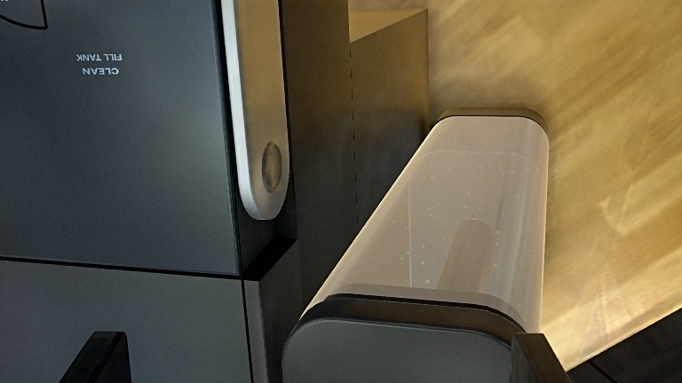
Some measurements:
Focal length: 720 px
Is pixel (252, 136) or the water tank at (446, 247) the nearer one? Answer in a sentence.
Pixel (252, 136) is closer.

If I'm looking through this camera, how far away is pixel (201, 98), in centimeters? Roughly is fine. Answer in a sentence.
The camera is 20 cm from pixel (201, 98).

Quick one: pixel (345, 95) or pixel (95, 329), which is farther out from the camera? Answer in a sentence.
I'd go with pixel (345, 95).

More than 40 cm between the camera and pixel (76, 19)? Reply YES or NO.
NO.

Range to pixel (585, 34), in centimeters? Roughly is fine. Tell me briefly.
Depth: 46 cm.

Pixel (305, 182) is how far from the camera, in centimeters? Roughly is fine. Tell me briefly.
Around 25 cm.

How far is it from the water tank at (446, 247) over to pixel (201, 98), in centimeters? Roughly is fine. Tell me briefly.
Somewhere around 10 cm.

